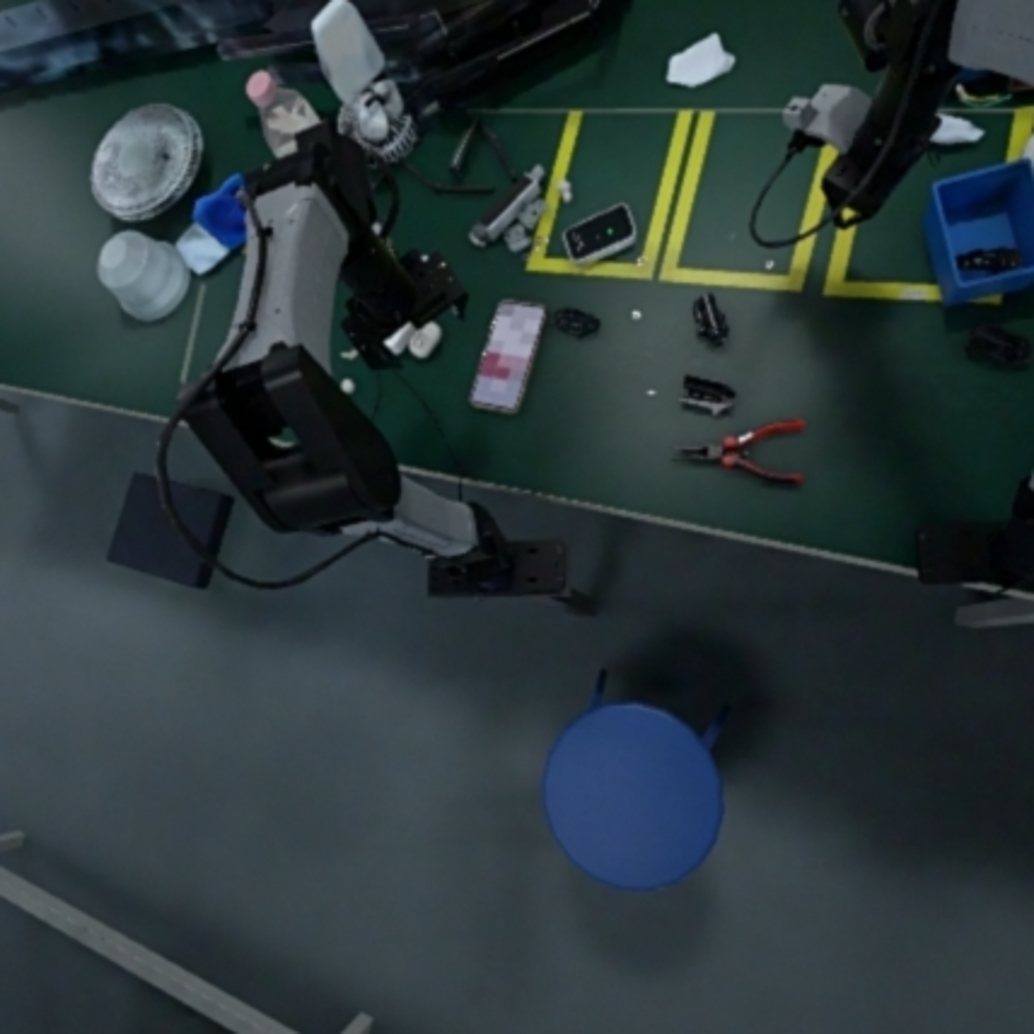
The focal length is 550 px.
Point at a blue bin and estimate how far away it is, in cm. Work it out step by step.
Location: (974, 221)
Endpoints: (974, 171), (1004, 291)
Size in pixels = √((1004 − 974)² + (291 − 171)²) = 124 px
Real size ≈ 14.7 cm
Depth = focal length × real size ÷ size in pixels = 550 × 14.7 ÷ 124 = 65.2 cm
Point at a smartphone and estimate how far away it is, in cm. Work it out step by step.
Location: (503, 382)
Endpoints: (492, 410), (525, 302)
Size in pixels = √((525 − 492)² + (410 − 302)²) = 113 px
Real size ≈ 17.3 cm
Depth = focal length × real size ÷ size in pixels = 550 × 17.3 ÷ 113 = 84.2 cm
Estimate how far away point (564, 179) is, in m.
0.847
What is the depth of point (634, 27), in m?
0.851
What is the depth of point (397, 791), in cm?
156.4
